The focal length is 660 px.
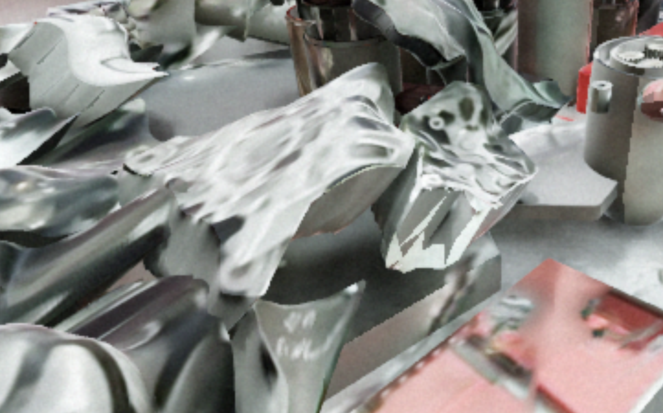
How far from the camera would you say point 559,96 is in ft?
1.808

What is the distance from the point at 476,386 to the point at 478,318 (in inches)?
2.21

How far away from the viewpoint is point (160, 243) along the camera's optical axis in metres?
0.366

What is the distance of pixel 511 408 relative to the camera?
341mm

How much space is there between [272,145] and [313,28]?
0.203 m

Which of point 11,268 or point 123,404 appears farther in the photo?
point 11,268

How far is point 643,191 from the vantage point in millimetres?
433

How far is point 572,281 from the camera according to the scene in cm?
41.8

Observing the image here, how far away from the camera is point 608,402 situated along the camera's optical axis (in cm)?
33.1

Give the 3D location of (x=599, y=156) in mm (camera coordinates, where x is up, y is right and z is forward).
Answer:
(36, 193, 446)

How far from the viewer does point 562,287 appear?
1.361 ft

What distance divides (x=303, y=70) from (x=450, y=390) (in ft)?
1.183

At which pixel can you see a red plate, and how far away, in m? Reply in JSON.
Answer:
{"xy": [564, 347], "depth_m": 0.370}

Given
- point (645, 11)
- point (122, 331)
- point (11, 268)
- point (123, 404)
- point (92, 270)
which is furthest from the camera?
point (645, 11)

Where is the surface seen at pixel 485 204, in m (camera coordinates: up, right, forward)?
(0.001, 0.086, 0.354)

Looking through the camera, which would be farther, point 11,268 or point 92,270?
point 11,268

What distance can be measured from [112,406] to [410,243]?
16.4 centimetres

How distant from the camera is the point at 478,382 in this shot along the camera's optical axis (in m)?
0.360
